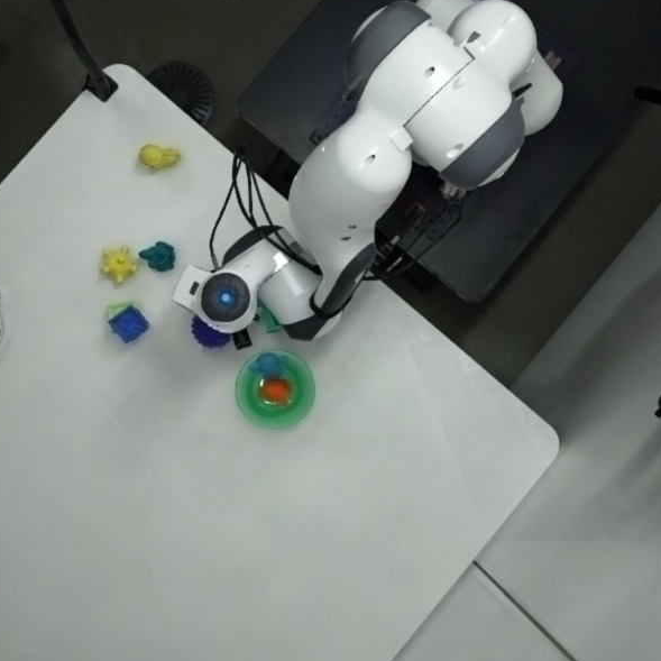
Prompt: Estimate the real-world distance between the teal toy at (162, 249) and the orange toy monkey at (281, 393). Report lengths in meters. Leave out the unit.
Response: 0.36

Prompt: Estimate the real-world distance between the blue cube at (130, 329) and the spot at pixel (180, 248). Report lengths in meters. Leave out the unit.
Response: 0.21

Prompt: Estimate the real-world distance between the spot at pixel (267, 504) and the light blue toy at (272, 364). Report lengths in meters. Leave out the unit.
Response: 0.30

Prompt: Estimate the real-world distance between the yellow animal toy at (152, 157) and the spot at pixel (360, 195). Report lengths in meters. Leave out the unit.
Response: 0.76

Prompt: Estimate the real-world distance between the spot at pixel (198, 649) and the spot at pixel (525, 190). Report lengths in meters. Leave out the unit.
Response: 1.10

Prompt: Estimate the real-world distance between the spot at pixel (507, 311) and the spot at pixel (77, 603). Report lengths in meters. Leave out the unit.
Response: 1.36

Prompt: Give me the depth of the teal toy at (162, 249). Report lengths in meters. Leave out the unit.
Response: 1.50

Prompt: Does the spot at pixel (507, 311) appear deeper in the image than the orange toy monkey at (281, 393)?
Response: Yes

